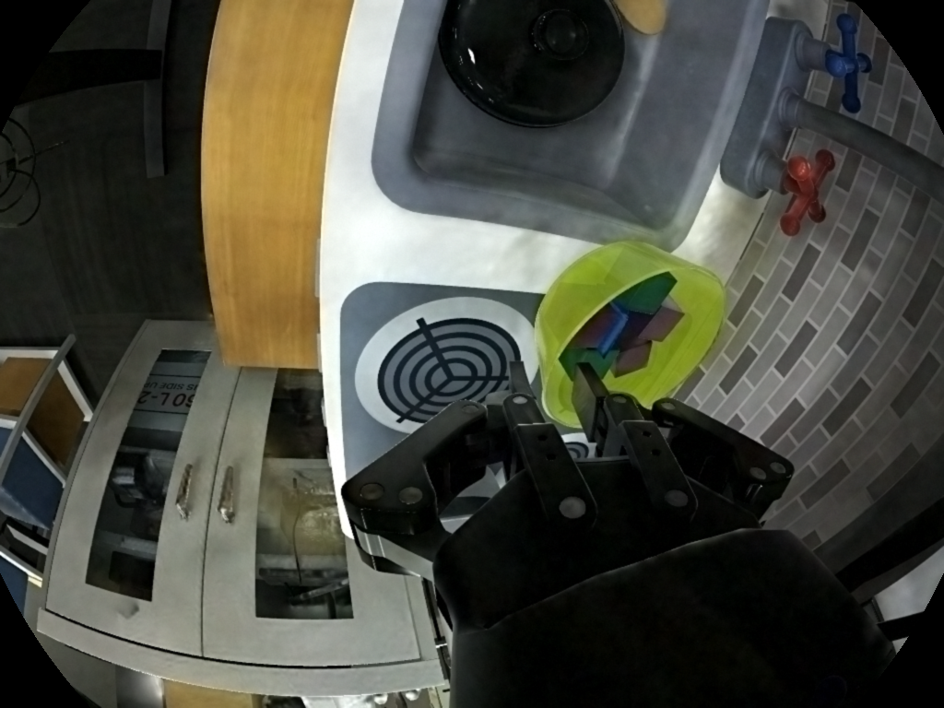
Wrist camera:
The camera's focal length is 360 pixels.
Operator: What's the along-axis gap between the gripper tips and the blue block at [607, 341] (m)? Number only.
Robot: 0.022
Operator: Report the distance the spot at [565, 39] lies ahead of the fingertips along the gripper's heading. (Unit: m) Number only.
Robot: 0.025
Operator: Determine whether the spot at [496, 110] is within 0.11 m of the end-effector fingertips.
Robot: No
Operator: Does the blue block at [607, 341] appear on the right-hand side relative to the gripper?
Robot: Yes
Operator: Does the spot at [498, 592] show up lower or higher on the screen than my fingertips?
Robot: Lower
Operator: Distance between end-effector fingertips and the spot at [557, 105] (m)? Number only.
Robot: 0.158
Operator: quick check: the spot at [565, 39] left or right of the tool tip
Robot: right
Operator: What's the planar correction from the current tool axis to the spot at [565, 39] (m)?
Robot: right by 0.011 and up by 0.177
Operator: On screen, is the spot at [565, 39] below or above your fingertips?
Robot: Above
